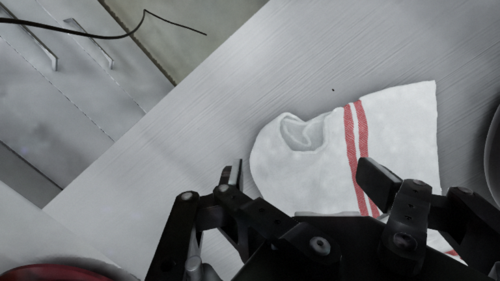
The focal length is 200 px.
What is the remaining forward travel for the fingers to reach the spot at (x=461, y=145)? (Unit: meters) ~0.066 m.
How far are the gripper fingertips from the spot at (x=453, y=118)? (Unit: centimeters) ~19.3 cm.
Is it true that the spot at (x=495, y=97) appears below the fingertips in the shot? No.
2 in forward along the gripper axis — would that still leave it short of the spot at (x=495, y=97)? Yes.
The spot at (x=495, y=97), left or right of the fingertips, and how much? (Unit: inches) Right: 8.5 in.
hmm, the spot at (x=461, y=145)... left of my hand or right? Right.
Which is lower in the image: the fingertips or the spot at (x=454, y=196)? The spot at (x=454, y=196).
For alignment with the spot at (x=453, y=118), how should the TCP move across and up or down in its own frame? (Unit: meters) Right: 0.180 m, up: 0.020 m.
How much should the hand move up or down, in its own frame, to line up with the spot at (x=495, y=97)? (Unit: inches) Up: 1.7 in.
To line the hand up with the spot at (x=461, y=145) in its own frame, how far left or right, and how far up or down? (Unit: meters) Right: 0.199 m, down: 0.010 m.
